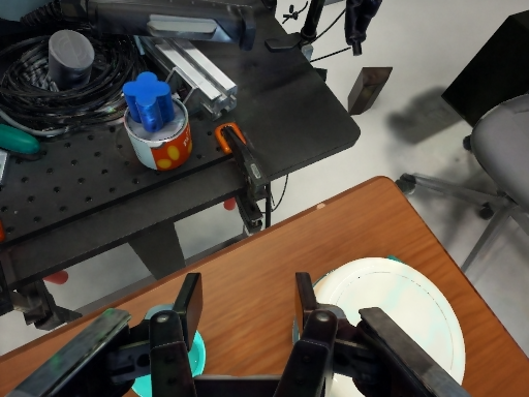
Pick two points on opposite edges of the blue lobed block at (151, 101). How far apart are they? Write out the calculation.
Real size ≈ 4.6 cm
Edges: (129, 109), (171, 94)
Size in pixels = √((171 - 129)² + (109 - 94)²) = 45 px
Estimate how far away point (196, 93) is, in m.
0.394
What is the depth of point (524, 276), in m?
1.199
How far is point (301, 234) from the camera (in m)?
0.334
